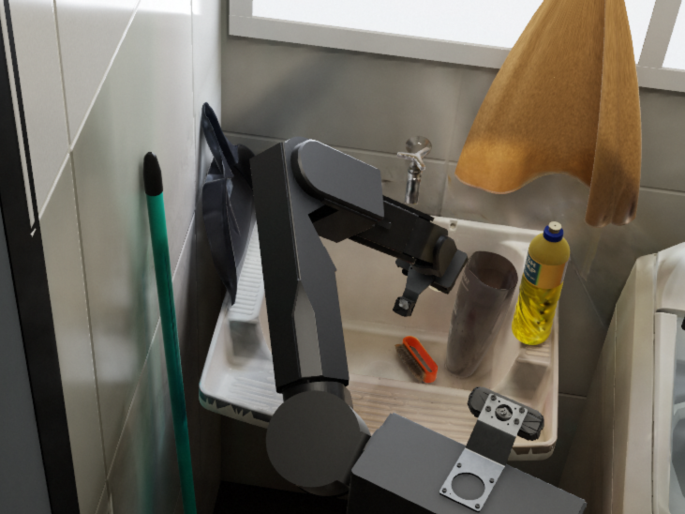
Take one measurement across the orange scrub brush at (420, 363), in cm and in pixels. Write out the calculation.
Real span ≈ 9.7 cm
Edges: (403, 340), (433, 381)
Span in pixels = √((433 - 403)² + (381 - 340)²) = 51 px
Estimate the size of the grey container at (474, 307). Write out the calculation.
Real span ≈ 24.0 cm
Edges: (457, 376), (498, 254)
Span in pixels = √((498 - 457)² + (376 - 254)²) = 129 px
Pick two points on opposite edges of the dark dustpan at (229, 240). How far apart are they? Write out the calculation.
Real span ≈ 27.0 cm
Edges: (226, 138), (231, 305)
Span in pixels = √((231 - 226)² + (305 - 138)²) = 167 px
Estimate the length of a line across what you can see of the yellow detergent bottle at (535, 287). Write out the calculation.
Real span ≈ 6.3 cm
Edges: (520, 284), (560, 294)
Span in pixels = √((560 - 520)² + (294 - 284)²) = 41 px
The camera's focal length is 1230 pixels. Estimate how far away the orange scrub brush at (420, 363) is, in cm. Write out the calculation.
Depth = focal length × real span / span in pixels = 1230 × 9.7 / 51 = 233.9 cm
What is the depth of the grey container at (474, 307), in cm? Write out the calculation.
Depth = focal length × real span / span in pixels = 1230 × 24.0 / 129 = 228.8 cm
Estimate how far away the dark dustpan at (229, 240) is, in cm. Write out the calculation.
Depth = focal length × real span / span in pixels = 1230 × 27.0 / 167 = 198.9 cm
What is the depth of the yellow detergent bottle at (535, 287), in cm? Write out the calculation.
Depth = focal length × real span / span in pixels = 1230 × 6.3 / 41 = 189.0 cm
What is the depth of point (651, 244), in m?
2.136
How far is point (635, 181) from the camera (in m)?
1.874
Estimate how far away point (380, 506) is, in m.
1.467
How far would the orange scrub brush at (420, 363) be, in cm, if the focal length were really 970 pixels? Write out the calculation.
Depth = focal length × real span / span in pixels = 970 × 9.7 / 51 = 184.5 cm
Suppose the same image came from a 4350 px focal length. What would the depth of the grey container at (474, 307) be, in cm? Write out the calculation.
Depth = focal length × real span / span in pixels = 4350 × 24.0 / 129 = 809.3 cm
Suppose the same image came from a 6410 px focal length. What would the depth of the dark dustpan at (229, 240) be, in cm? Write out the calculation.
Depth = focal length × real span / span in pixels = 6410 × 27.0 / 167 = 1036.3 cm
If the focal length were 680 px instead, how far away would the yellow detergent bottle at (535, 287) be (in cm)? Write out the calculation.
Depth = focal length × real span / span in pixels = 680 × 6.3 / 41 = 104.5 cm
